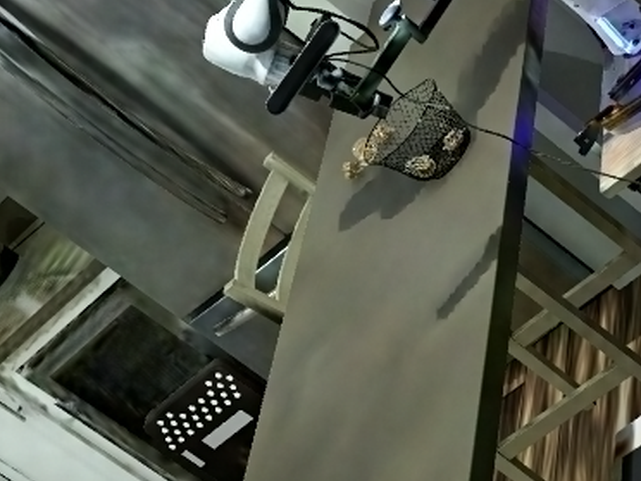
The z-distance from the camera to the spot at (638, 447) is 3.27 m.
The distance between the lens and the spot at (595, 185) is 4.96 m.
The distance between the lens and the spot at (629, 257) is 4.48 m.
